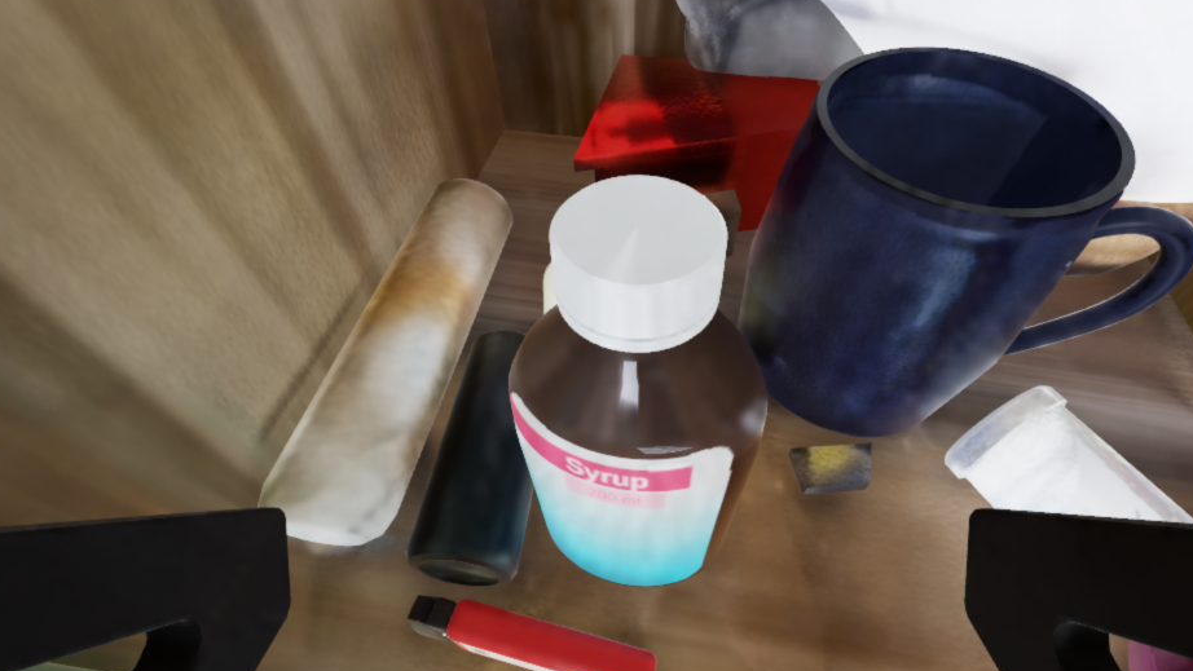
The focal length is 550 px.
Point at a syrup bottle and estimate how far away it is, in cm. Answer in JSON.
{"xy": [650, 477], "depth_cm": 12.2}
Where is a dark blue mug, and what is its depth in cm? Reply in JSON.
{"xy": [897, 163], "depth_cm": 21.5}
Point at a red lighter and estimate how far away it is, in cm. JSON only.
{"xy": [493, 638], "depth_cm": 16.2}
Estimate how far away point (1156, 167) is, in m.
0.19
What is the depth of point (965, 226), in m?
0.14
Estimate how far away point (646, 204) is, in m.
0.10
